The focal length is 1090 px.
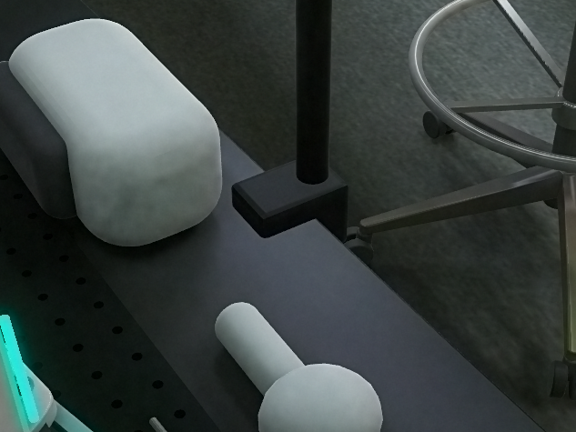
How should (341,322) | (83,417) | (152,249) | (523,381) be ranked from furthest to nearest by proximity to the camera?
(523,381)
(152,249)
(341,322)
(83,417)

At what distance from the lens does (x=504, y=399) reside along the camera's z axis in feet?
1.977

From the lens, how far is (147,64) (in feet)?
2.330

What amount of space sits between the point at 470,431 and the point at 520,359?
1.190 metres

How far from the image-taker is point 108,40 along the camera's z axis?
2.401ft

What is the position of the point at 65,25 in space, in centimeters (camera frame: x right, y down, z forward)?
(-15.5, -13.2, 74.9)

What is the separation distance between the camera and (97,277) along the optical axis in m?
0.662

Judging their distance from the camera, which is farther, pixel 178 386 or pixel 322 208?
pixel 322 208

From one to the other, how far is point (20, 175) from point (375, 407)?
299mm

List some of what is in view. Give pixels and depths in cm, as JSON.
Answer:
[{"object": "white ball handle", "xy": [320, 430], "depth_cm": 53.8}, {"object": "white rounded box", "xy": [91, 81], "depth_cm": 69.4}]

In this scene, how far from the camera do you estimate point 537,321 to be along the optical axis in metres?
1.803

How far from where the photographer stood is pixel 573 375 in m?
1.661

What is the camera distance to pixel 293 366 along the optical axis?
58.2 centimetres

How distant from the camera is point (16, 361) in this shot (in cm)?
50.2

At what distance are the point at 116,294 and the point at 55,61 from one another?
16.5 centimetres

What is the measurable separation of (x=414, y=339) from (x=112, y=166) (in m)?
0.205

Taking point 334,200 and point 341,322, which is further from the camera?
point 334,200

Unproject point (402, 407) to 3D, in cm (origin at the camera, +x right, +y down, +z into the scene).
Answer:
(6.3, 10.5, 59.8)
